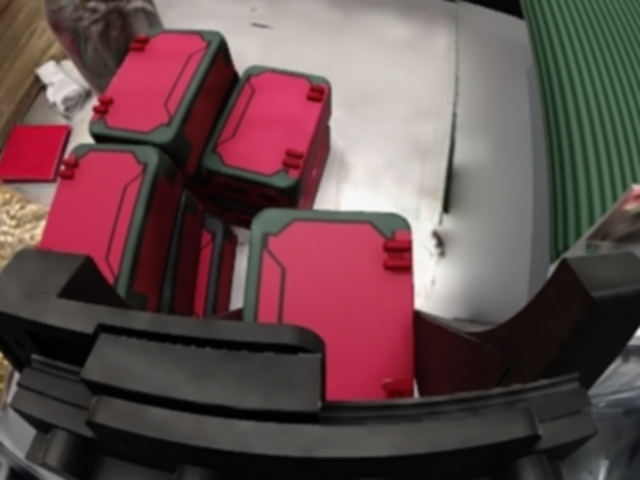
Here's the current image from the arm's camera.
1. the red flat block at x=32, y=165 further from lens than pixel x=188, y=213
(A) Yes (B) No
A
2. I need to know: is pixel x=172, y=386 nearer the camera than pixel x=444, y=358 is?
(A) Yes (B) No
A
3. Estimate the distance from the camera to pixel x=403, y=355.
(A) 9.3 inches (B) 5.6 inches (C) 2.1 inches (D) 3.4 inches
B
